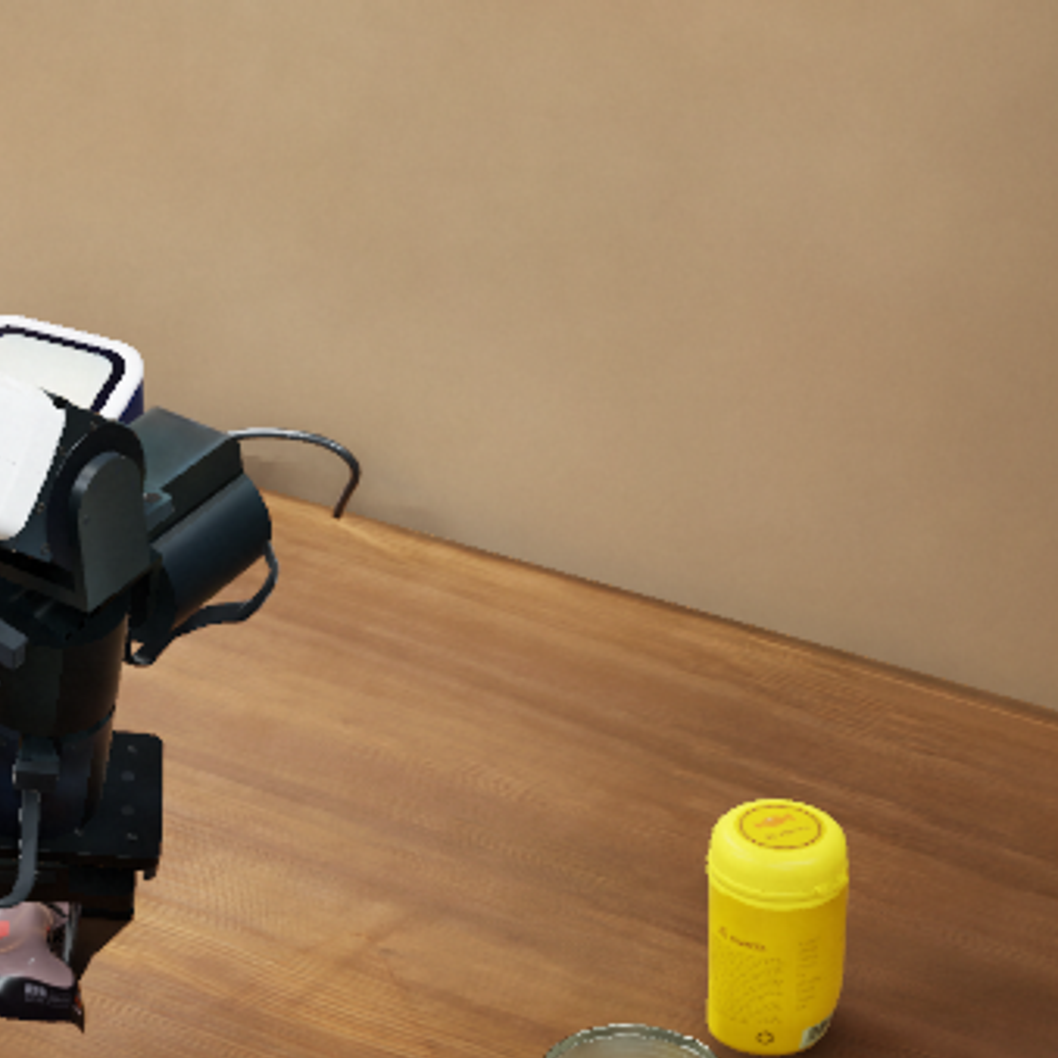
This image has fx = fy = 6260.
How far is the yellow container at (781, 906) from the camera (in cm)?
254.3
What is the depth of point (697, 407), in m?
2.803
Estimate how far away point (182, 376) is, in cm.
291.4
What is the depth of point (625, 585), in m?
2.869
